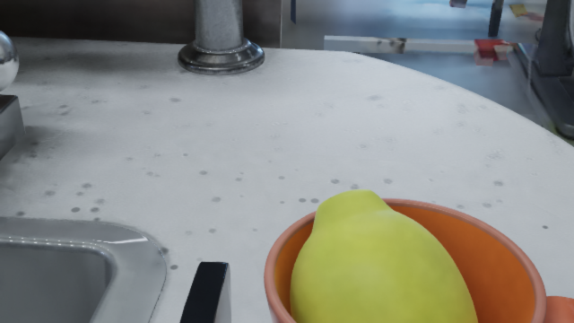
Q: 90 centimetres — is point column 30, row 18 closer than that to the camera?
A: yes
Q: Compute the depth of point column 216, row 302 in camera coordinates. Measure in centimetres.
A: Around 13.2 centimetres.
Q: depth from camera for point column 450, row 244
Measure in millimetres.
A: That's 167 millimetres.
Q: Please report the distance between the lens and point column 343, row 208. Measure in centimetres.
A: 15.0 centimetres from the camera.
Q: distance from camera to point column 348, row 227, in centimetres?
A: Point column 348, row 227 sits about 14.5 centimetres away.
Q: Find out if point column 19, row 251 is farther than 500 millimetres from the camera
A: no
